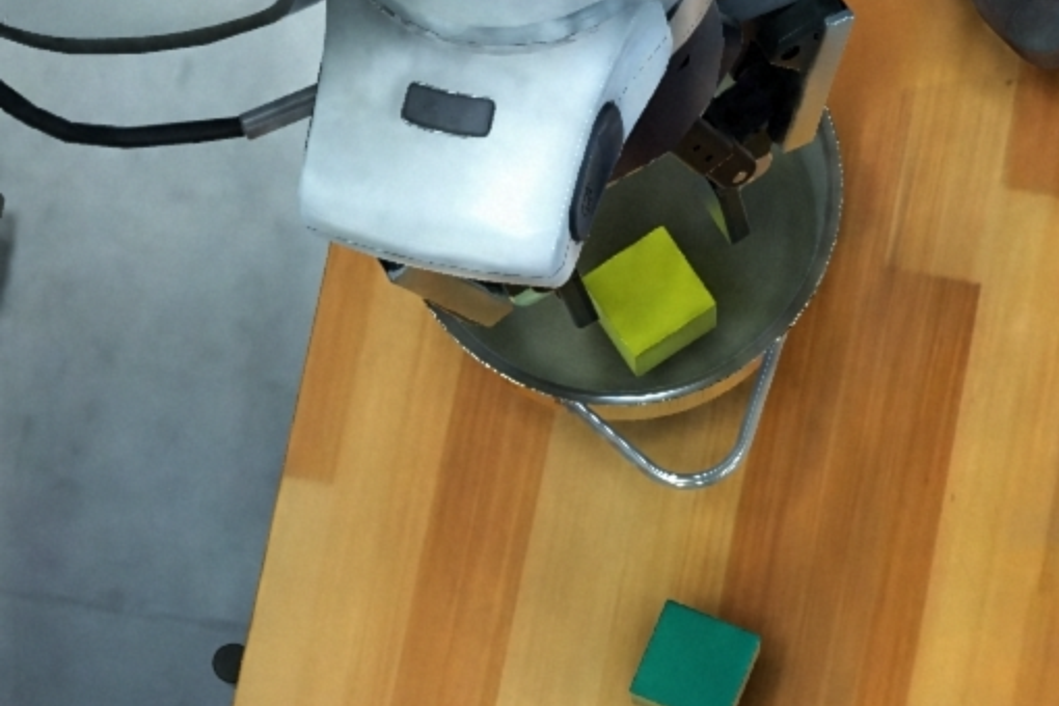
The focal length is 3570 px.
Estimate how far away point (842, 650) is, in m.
1.05
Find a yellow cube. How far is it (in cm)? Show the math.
Location: (636, 306)
Edges: (606, 330), (693, 272)
Span in the image = √((693 - 606)² + (330 - 272)²) = 105 px
Physical span ≈ 3.2 cm
Depth = focal length × physical span / span in the image = 3570 × 3.2 / 105 = 108.8 cm
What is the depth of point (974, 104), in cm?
109.1
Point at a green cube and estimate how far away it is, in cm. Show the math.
Location: (680, 680)
Edges: (645, 649), (743, 689)
Span in the image = √((743 - 645)² + (689 - 649)²) = 106 px
Physical span ≈ 3.0 cm
Depth = focal length × physical span / span in the image = 3570 × 3.0 / 106 = 101.0 cm
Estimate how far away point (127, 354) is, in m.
1.66
